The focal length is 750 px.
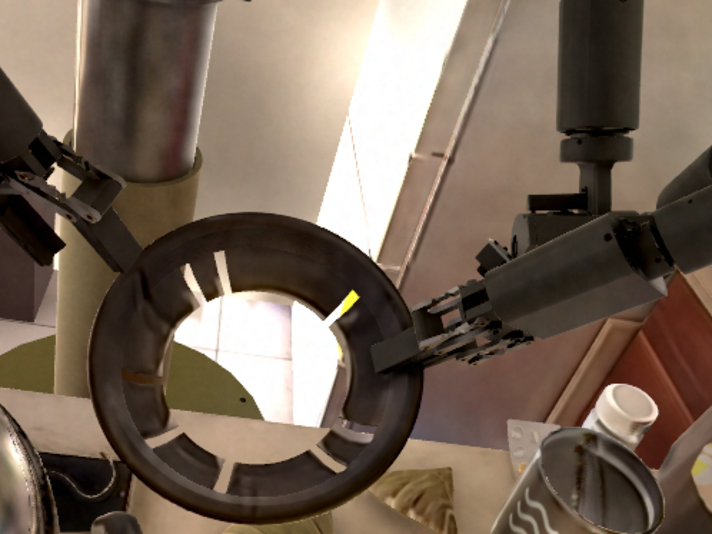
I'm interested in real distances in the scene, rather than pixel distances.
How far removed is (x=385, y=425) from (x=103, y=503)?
10.47 inches

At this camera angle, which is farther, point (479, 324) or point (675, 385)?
point (675, 385)

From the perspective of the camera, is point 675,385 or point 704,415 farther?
point 675,385

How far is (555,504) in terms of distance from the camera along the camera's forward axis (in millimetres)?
541

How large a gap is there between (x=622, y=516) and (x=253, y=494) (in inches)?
11.60

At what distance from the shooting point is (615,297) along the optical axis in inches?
20.29

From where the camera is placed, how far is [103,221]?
0.485 m

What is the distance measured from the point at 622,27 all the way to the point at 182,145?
449mm

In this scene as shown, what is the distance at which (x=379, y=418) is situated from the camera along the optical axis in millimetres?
589

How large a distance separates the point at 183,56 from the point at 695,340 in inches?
37.22

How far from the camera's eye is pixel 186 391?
54.53 inches

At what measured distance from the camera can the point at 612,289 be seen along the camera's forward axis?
50.2 centimetres

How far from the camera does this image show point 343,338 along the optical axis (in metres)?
0.639

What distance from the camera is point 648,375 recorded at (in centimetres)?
135.6

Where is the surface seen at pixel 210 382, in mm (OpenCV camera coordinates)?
(-277, 221, 1419)

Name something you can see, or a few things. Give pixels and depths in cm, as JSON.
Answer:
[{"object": "black pot stand ring", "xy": [266, 267], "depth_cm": 65.0}, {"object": "leaf parcel", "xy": [433, 514], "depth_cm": 68.6}, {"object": "steel tumbler", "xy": [542, 528], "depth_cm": 55.5}]

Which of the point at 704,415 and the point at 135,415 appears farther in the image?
the point at 704,415

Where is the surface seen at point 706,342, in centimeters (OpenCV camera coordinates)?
(55.8, 12.1, 122.6)
